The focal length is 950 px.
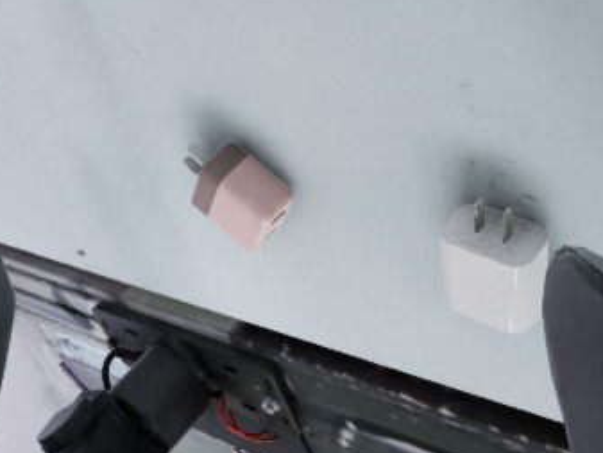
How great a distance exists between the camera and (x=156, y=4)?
46.2cm

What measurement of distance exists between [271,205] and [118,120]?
0.131m

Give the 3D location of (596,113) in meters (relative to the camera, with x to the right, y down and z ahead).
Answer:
(0.106, -0.040, 0.342)

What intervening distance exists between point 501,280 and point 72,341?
1.892ft

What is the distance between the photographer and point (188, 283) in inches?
25.28

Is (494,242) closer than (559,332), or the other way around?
(559,332)

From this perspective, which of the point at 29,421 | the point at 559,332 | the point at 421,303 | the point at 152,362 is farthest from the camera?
the point at 29,421

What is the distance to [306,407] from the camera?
0.646 metres

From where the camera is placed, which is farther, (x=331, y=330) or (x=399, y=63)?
(x=331, y=330)

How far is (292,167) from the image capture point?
1.573 feet

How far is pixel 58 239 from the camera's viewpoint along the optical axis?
736mm

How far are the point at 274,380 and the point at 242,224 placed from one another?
0.173m

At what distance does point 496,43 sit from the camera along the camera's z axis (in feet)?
1.146

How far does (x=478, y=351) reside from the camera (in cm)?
48.3

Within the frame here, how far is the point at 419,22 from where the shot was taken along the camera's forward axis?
36.5 cm

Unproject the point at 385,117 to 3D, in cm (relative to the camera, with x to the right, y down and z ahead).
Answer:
(3.6, -4.7, 41.2)

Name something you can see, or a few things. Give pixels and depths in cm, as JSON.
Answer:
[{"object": "pink small plug adapter", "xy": [228, 172], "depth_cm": 48.1}, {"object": "white plug adapter", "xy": [510, 273], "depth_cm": 38.3}]

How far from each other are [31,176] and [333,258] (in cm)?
28.4
